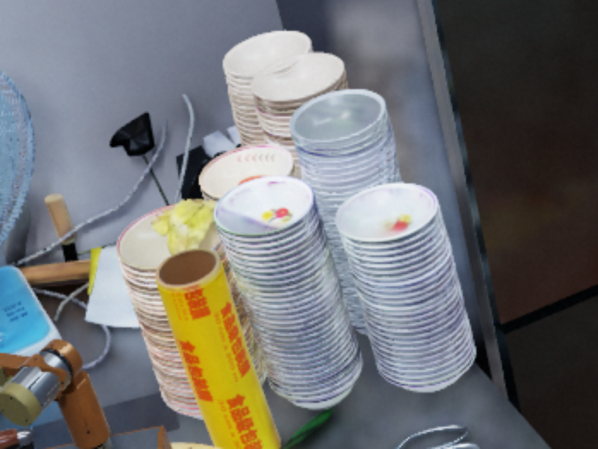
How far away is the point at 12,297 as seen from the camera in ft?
8.341

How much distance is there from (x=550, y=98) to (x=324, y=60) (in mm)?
401

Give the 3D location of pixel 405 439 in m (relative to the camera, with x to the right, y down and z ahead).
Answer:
(0.139, 0.281, 2.143)

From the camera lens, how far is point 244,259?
2.064 meters

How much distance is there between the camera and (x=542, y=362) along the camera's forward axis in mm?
2268

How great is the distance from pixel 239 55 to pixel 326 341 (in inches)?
20.62

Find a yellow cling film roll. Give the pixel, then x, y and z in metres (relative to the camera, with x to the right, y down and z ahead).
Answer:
(209, 353), at (-0.111, 0.162, 2.052)

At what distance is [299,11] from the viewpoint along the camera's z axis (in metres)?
2.542

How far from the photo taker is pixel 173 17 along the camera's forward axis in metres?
2.605

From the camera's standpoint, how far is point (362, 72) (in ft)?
7.663

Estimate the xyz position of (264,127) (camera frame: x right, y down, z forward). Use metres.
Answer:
(-0.049, -0.137, 2.341)

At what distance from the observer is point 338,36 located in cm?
238.3

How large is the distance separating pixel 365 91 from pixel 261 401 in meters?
0.448

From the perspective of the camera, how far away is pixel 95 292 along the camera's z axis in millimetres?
2558

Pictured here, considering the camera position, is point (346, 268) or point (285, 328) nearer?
point (285, 328)

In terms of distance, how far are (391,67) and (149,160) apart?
0.632 m
